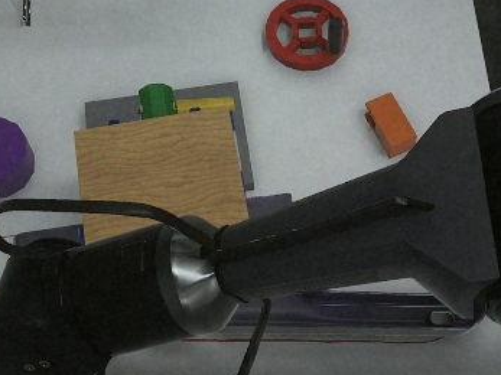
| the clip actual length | 5.1 centimetres |
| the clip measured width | 3.0 centimetres |
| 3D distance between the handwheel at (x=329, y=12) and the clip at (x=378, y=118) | 12.1 centimetres |
